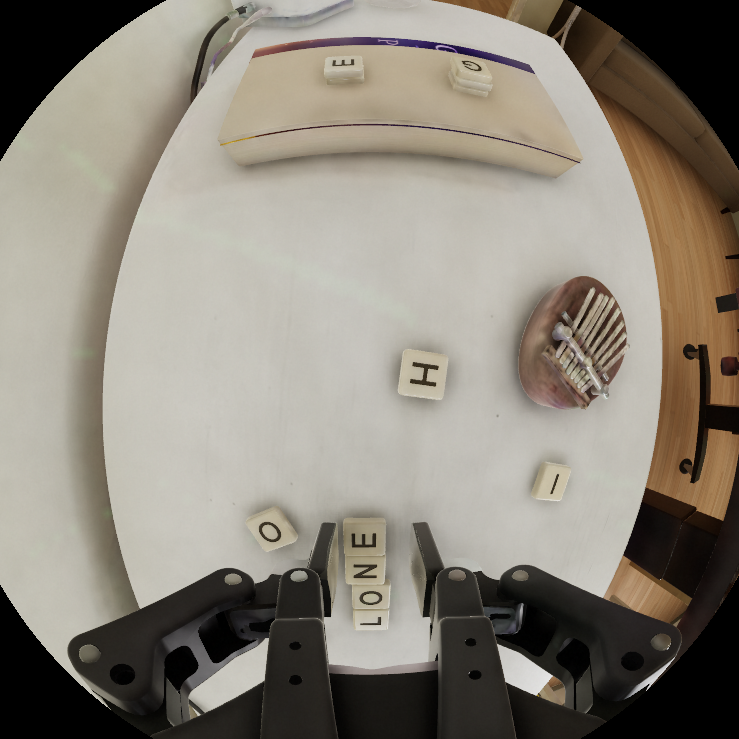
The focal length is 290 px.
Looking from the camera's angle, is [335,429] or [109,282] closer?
[335,429]

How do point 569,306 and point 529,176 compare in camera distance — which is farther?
point 529,176

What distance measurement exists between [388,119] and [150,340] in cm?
15.8

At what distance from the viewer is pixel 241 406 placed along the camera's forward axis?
0.401 feet

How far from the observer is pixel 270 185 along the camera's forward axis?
12.5cm

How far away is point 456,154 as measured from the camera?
0.124 metres

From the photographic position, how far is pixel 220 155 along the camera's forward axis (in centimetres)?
12.5

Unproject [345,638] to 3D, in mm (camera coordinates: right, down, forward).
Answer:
(-14, 159, 120)

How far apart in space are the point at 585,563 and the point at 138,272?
0.329 meters

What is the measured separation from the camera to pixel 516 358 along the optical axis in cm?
12.6

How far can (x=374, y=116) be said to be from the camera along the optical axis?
0.097 m

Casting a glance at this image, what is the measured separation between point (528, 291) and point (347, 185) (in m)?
0.104

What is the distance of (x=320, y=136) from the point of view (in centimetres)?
10.9

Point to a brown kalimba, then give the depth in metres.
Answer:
[586, 322], 0.101 metres

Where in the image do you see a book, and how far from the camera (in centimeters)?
[416,101], 9.8 centimeters

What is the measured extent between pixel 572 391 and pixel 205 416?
165 mm

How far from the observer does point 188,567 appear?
0.119 meters

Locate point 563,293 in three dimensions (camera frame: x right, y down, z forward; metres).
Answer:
(0.087, -0.034, 0.108)

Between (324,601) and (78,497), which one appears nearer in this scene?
(324,601)
